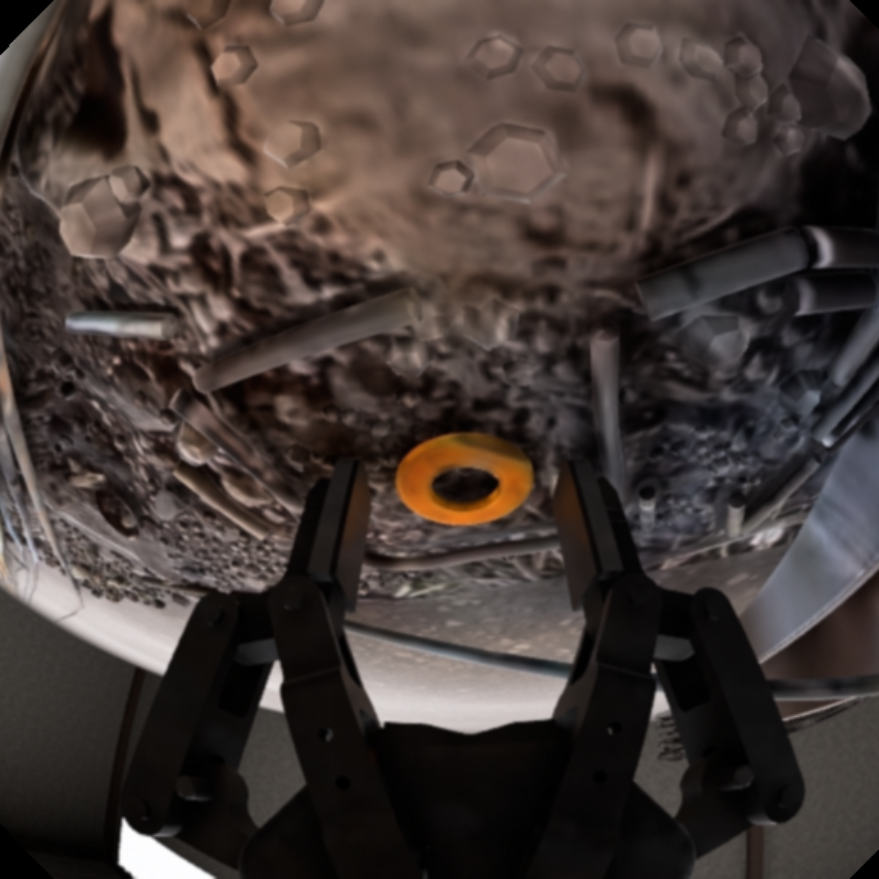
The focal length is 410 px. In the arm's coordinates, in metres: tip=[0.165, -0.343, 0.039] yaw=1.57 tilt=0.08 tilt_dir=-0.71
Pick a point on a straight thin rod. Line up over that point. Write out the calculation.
Straight thin rod: pixel (196, 482)
Going straight down, the gripper lands at: (464, 451)
Error right in the image ~ -0.098 m
Error up in the image ~ -0.012 m
Image right, in the arm's axes = (cos(yaw), sin(yaw)) = (cos(1.57), sin(1.57)) = (0.001, 1.000)
Image up, in the arm's axes = (-sin(yaw), cos(yaw)) = (-1.000, 0.001)
Move = error right * image right + error up * image up = -0.098 * (0.001, 1.000) + (-0.012) * (-1.000, 0.001) = (0.012, -0.098) m
New position = tip + move = (0.165, -0.343) + (0.012, -0.098) = (0.177, -0.441) m
Length of the move = sqrt(0.012**2 + (-0.098)**2) = 0.099 m
Lined up before moving (within 0.02 m)? 0.099 >= 0.02, so no
